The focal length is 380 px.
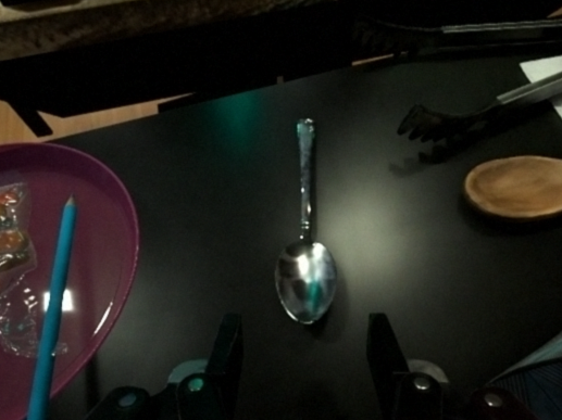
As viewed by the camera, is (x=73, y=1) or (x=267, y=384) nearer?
(x=267, y=384)

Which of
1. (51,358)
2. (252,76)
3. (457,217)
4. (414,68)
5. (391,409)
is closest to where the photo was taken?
(391,409)

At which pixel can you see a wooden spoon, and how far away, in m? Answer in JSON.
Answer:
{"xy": [519, 177], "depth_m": 0.246}

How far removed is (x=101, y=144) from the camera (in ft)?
0.95

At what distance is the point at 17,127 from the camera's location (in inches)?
53.17

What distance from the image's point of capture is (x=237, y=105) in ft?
1.00

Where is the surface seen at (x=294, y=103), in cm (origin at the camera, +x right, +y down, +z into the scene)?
(1.1, -8.3, 30.4)

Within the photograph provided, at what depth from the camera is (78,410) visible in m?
0.19

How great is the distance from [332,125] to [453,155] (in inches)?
3.56

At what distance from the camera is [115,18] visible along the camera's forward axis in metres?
0.30

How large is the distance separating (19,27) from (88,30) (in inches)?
1.80

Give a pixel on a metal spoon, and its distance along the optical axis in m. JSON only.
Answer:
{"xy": [299, 296], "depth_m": 0.210}

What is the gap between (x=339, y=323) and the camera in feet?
0.68

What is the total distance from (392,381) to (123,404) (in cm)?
8.1

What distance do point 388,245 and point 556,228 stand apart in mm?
107

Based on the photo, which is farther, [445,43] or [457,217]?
[445,43]

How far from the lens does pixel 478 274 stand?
0.22 meters

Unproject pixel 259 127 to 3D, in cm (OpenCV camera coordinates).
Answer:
(-1.6, -6.2, 29.2)

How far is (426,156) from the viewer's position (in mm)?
269
